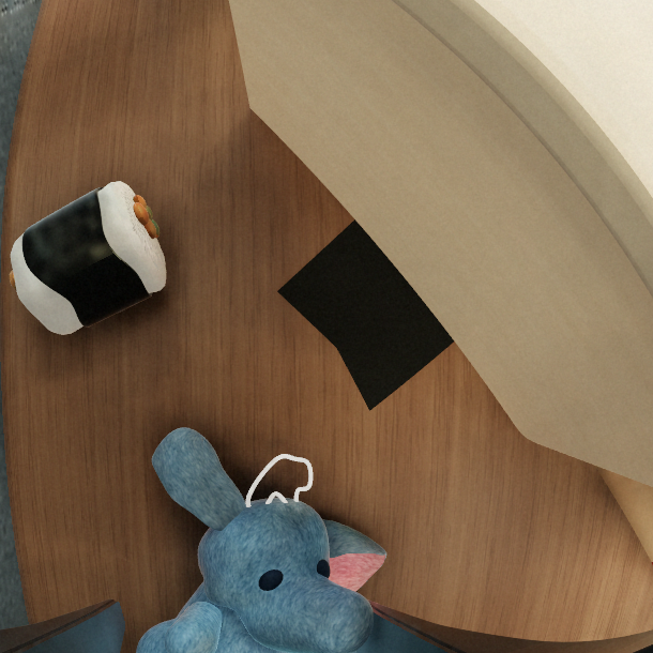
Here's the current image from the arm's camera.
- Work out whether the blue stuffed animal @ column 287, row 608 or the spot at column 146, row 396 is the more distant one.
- the spot at column 146, row 396
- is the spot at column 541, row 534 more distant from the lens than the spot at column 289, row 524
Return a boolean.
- true
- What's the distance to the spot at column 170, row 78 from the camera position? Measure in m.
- 0.133 m
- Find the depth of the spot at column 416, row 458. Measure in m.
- 0.133 m
